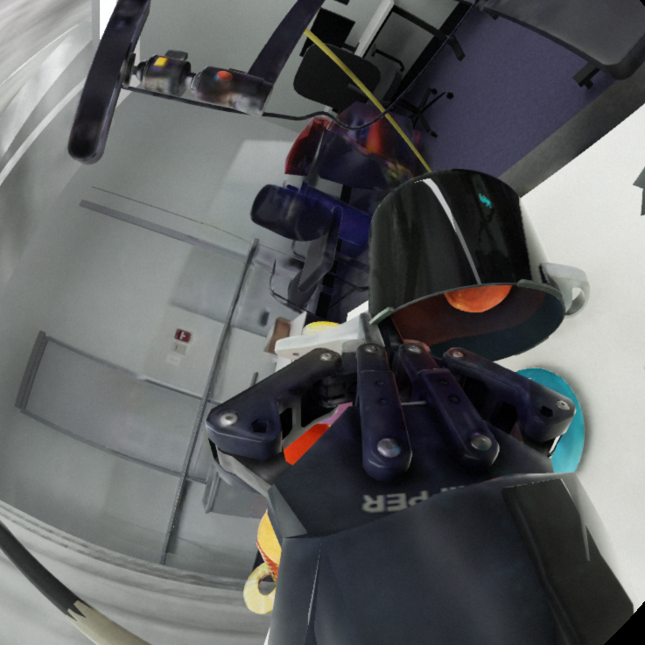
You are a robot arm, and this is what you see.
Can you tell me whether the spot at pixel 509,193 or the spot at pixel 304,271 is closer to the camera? spot at pixel 509,193
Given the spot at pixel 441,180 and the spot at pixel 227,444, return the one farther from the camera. spot at pixel 441,180
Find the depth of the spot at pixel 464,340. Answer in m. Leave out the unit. 0.218
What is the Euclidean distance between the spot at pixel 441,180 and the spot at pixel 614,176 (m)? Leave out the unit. 0.176
